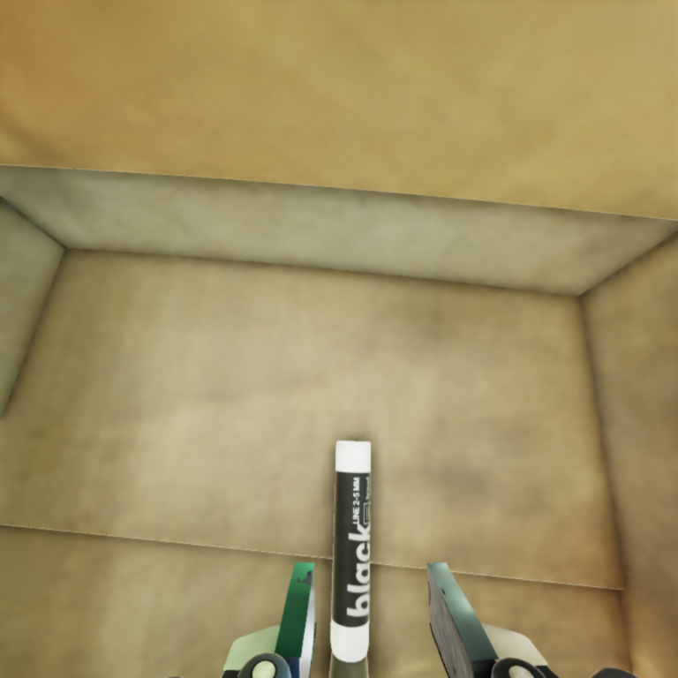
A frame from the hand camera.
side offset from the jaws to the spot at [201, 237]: left 10cm
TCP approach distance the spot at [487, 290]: 8cm
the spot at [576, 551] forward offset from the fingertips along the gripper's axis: 5cm
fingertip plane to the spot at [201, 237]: 6cm
